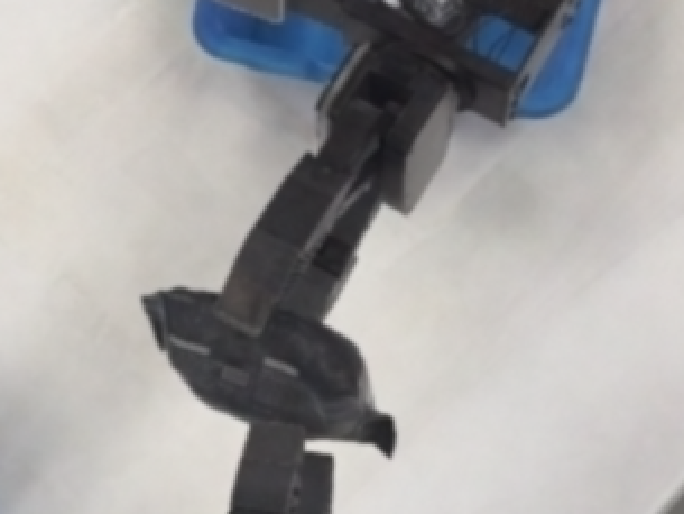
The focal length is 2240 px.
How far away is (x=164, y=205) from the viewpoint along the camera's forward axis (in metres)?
1.41

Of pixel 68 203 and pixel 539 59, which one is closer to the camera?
pixel 539 59

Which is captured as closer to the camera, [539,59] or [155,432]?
[539,59]

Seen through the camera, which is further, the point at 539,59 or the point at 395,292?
the point at 395,292

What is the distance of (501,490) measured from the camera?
1.34 metres

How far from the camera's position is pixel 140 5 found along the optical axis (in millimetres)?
1459

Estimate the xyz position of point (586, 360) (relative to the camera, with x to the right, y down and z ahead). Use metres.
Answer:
(0.149, 0.063, 1.371)

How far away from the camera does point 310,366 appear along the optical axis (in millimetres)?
1025

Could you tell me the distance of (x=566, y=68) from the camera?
135.1cm

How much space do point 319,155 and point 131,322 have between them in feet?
1.22

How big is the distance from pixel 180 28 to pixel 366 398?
1.606 ft

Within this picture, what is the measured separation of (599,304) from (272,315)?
0.40m

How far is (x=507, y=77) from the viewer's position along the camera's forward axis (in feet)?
3.60

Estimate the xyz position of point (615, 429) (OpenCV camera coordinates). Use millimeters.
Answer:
(165, 104, 1356)

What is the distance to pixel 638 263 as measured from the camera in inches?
54.82

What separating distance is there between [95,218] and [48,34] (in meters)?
0.13

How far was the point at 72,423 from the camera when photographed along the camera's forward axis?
1.36 m
